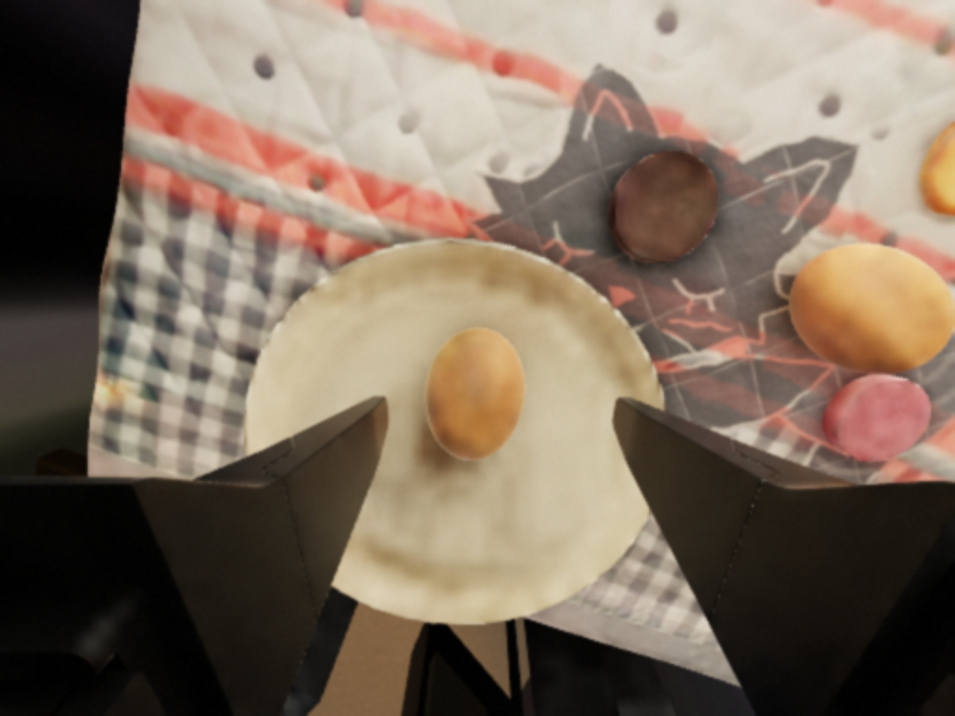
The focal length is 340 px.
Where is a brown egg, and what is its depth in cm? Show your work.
Pixel: (873, 312)
Opposite edges: (871, 244), (871, 374)
Size in pixels = 374 − 244 = 130 px
True size ≈ 5.2 cm
Depth = focal length × true size ÷ size in pixels = 340 × 5.2 ÷ 130 = 13.6 cm
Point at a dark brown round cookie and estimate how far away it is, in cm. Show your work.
Pixel: (655, 220)
Opposite edges: (663, 151), (663, 262)
Size in pixels = 262 − 151 = 111 px
True size ≈ 4.5 cm
Depth = focal length × true size ÷ size in pixels = 340 × 4.5 ÷ 111 = 13.8 cm
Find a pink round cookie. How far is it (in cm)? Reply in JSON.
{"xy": [890, 420], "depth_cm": 17.0}
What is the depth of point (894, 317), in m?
0.126
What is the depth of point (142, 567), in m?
0.040
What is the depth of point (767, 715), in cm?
6.0
